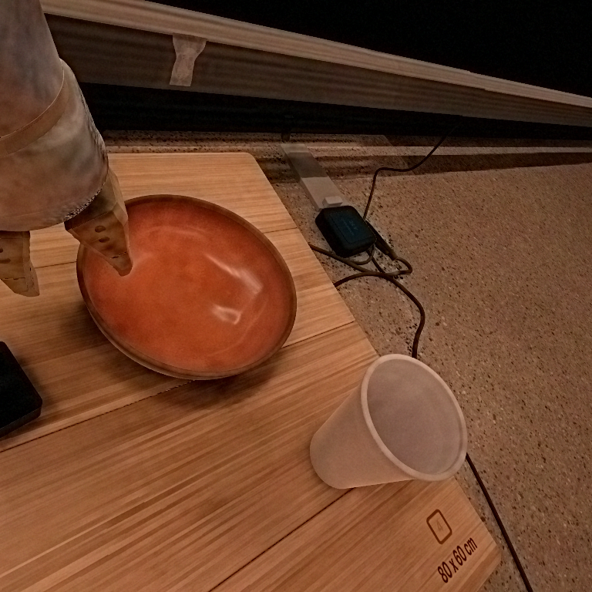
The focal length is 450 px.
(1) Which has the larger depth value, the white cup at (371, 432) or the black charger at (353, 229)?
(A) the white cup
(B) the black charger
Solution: (B) the black charger
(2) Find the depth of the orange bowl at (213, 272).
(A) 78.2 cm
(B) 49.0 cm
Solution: (B) 49.0 cm
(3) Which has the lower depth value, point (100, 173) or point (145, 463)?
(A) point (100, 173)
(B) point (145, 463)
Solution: (A) point (100, 173)
